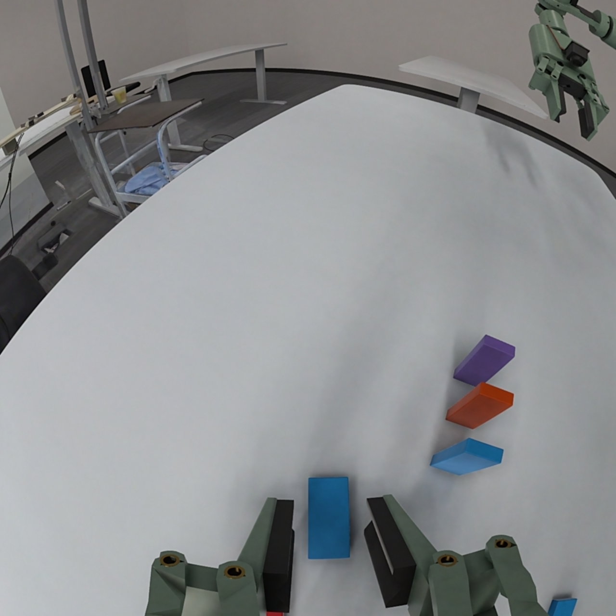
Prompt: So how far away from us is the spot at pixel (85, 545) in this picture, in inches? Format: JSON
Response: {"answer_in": 4.1}

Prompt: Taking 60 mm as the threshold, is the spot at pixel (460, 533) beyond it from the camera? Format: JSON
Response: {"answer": true}

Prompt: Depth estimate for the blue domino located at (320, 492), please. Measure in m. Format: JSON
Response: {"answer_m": 0.132}

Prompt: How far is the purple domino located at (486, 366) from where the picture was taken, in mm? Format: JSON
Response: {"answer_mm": 151}

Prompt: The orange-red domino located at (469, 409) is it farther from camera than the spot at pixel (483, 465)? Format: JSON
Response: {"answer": true}

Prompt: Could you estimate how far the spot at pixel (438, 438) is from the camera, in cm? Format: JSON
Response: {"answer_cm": 15.3}

